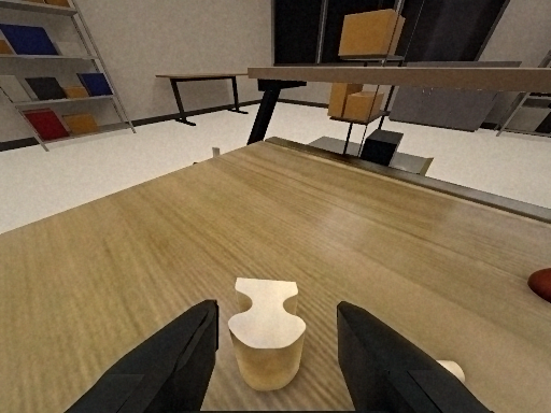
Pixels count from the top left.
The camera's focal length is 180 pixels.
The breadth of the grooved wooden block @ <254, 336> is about 0.032 meters.
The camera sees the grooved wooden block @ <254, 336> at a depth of 0.072 meters.
